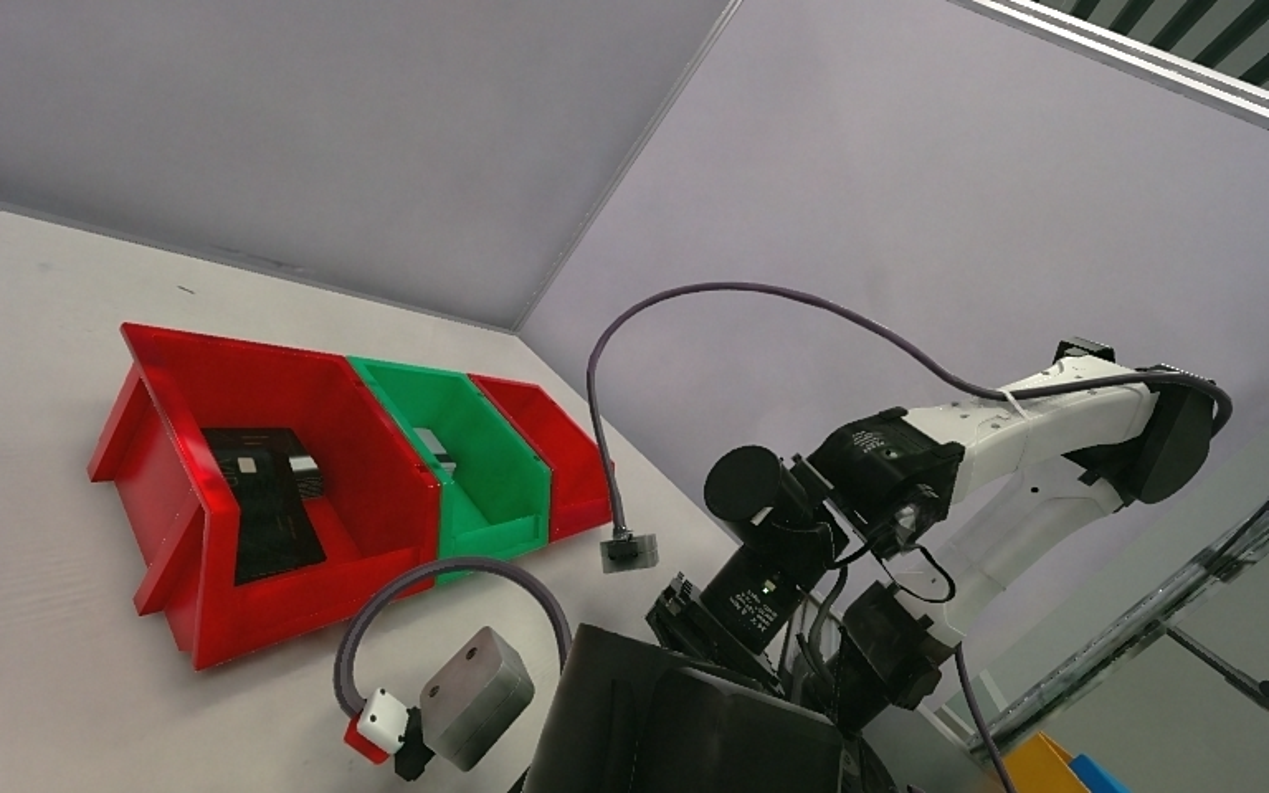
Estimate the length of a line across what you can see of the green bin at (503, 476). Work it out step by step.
Physical span ≈ 18.5 cm
Edges: (426, 366), (512, 558)
Span in pixels = √((512 − 426)² + (558 − 366)²) = 210 px
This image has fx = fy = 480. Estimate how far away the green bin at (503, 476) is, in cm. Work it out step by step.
Distance = focal length × physical span / span in pixels = 480 × 18.5 / 210 = 42.3 cm
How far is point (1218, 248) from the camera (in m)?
0.63
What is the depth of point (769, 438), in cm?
84.9
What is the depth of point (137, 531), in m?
0.25
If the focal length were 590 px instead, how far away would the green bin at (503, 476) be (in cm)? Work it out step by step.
Distance = focal length × physical span / span in pixels = 590 × 18.5 / 210 = 52.0 cm
